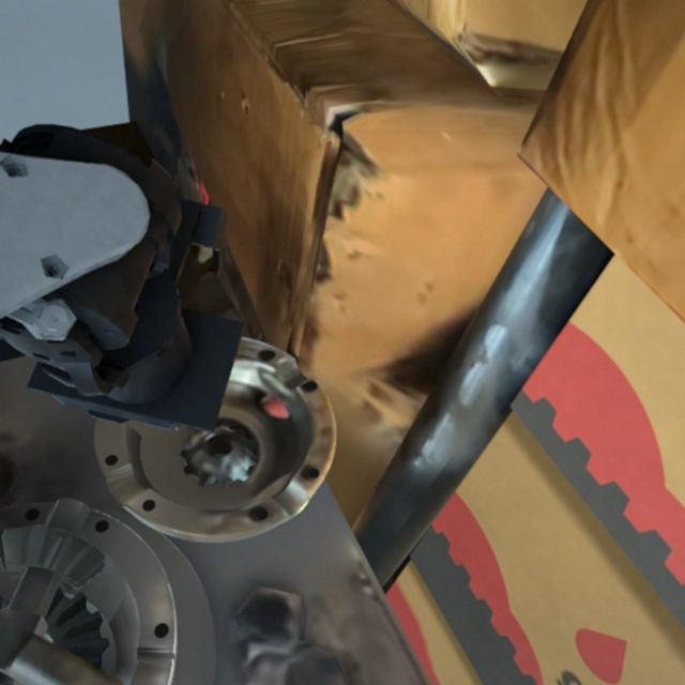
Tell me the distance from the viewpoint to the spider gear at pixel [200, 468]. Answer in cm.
43.0 centimeters.
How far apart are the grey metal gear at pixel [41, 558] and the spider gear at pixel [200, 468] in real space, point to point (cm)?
12.5 centimeters.
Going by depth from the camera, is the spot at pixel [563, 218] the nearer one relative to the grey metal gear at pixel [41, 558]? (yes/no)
No.
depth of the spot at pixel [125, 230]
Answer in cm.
18.2 centimeters.
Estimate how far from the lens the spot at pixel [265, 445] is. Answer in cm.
45.7 centimeters.
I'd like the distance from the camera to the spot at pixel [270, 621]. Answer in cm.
39.2 centimeters.
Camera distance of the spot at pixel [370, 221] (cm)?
56.8 centimeters.
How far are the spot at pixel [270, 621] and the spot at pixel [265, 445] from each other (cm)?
12.5 centimeters.
